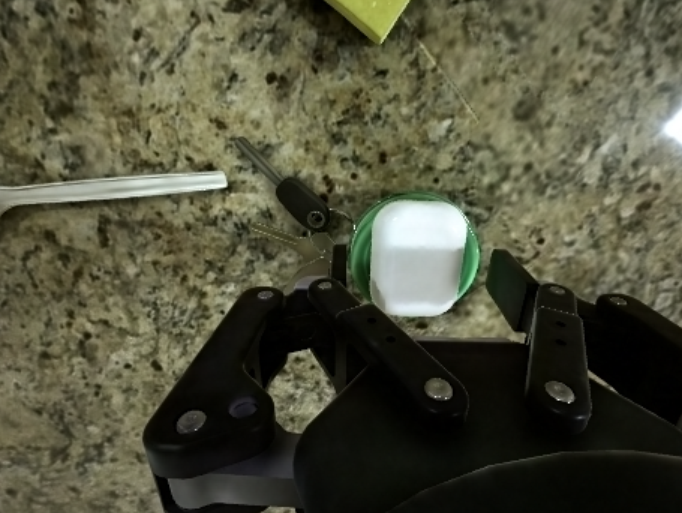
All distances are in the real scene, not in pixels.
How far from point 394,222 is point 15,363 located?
26.7 centimetres

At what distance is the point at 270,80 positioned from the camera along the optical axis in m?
0.166

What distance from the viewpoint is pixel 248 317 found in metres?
0.102

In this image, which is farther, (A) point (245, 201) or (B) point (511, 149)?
(A) point (245, 201)

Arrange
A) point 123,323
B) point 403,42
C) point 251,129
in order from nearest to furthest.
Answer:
point 403,42, point 251,129, point 123,323

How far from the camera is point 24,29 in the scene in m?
0.166

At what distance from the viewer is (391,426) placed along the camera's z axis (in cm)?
7.1

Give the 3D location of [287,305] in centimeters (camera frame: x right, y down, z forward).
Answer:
(-1.7, 1.6, 11.8)

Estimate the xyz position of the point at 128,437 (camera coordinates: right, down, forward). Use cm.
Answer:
(-15.2, 13.0, 27.0)

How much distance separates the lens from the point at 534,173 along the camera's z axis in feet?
0.571

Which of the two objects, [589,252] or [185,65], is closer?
[185,65]

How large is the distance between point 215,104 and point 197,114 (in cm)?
1.1

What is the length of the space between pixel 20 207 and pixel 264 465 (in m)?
0.216

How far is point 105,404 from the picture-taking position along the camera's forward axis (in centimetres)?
25.8

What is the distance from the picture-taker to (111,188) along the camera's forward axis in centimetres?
19.0

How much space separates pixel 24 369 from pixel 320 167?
0.787 ft

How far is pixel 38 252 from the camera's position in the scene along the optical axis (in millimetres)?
213

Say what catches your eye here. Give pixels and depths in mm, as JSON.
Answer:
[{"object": "keys", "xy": [315, 251], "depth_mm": 196}, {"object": "white rounded case", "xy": [432, 236], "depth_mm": 152}]
